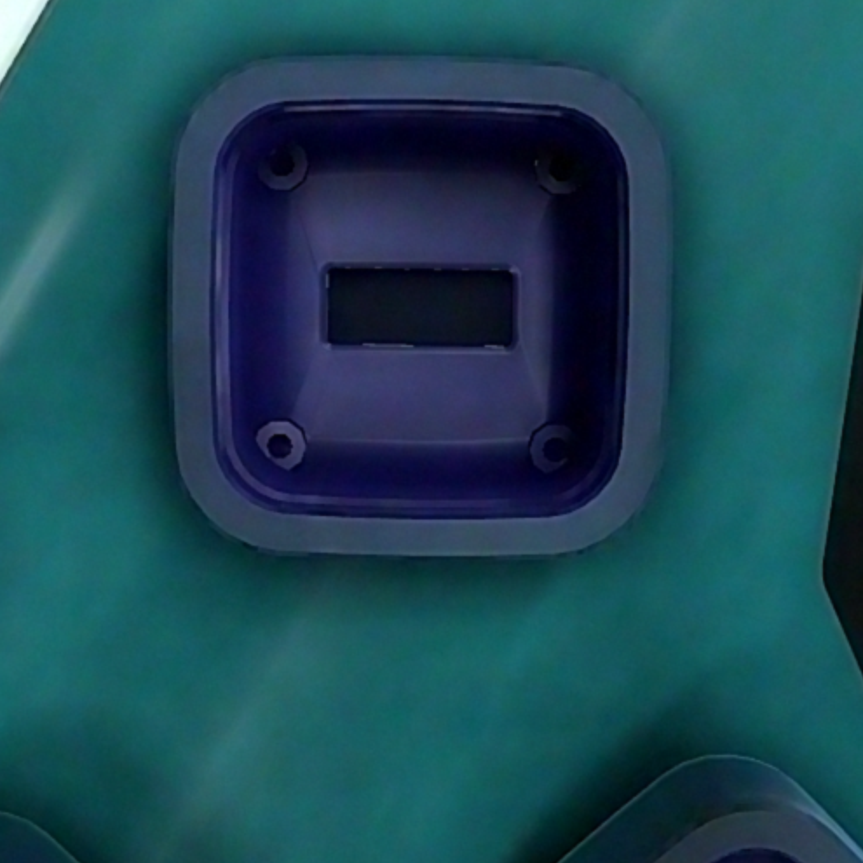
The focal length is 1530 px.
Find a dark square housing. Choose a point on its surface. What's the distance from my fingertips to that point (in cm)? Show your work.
Where the fingertips would meet: at (395, 388), depth ≈ 7.7 cm
Dark square housing: at (482, 387), depth ≈ 10.8 cm
Ahead = object depth - fingertip depth = 10.8 - 7.7 = 3.1 cm
Right of the fingertips ≈ 0.5 cm
Down from the fingertips ≈ 0.0 cm
Distance = √(ahead² + right² + down²) = √(3.1² + 0.5² + 0.0²) = 3.1 cm
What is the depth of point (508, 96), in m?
0.094
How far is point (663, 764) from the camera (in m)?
0.114
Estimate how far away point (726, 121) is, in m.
0.110
